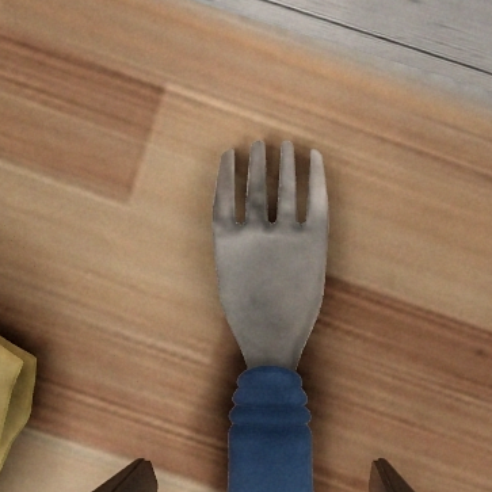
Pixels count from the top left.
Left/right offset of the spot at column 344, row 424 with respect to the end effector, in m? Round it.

0.02 metres right

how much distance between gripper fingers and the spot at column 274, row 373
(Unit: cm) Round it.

2 centimetres

